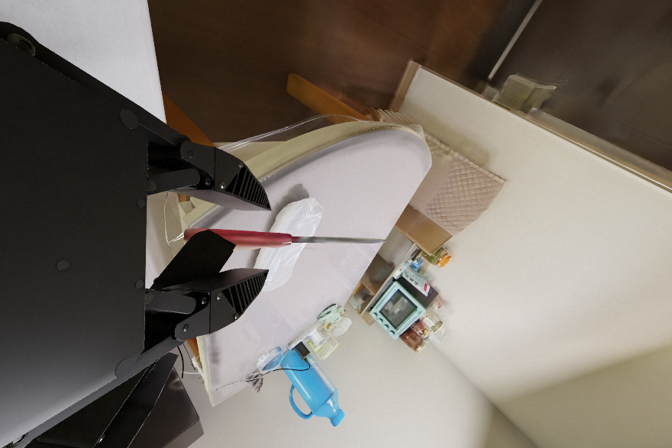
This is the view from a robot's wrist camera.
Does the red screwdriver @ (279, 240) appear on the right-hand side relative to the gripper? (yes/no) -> yes
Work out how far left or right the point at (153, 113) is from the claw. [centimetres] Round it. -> left: 16 cm
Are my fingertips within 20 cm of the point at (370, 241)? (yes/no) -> yes
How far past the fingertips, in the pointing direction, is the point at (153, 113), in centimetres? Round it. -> 6 cm
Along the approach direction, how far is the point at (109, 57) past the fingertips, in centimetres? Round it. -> 1 cm
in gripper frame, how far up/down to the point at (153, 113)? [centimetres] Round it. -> up: 14 cm
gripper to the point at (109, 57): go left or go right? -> left
